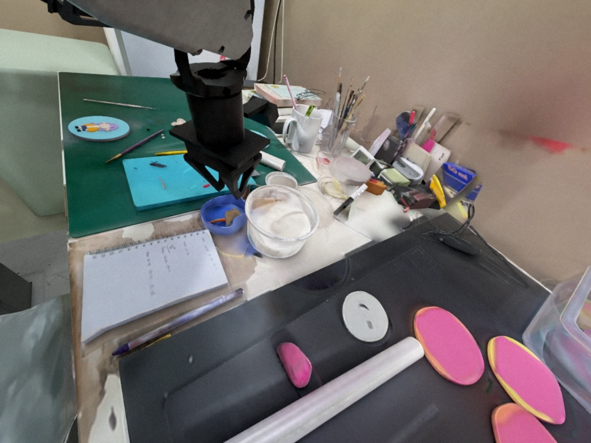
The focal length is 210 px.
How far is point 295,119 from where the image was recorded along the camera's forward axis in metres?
0.526

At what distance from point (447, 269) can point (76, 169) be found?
67.7 centimetres

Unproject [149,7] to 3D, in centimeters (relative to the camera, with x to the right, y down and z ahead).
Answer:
(-6.8, -10.0, 9.7)

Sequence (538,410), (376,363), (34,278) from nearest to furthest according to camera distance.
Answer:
(376,363) < (538,410) < (34,278)

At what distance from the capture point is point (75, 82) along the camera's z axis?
537 millimetres

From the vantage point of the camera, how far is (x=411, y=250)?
394 millimetres

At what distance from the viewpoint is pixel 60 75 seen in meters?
0.543

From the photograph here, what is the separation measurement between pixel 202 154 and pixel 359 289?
0.279 m

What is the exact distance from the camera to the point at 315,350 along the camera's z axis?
23.8 cm

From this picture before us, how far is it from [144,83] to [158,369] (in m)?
0.777

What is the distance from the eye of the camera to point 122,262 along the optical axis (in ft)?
0.873

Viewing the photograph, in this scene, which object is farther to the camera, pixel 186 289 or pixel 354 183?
pixel 354 183

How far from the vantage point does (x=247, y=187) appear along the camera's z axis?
0.408m

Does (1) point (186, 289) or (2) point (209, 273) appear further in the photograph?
(2) point (209, 273)

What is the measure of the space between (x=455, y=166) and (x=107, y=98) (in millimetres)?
891

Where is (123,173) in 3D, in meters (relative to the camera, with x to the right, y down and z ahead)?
(-0.308, -0.086, 0.373)

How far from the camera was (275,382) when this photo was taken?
20.9cm

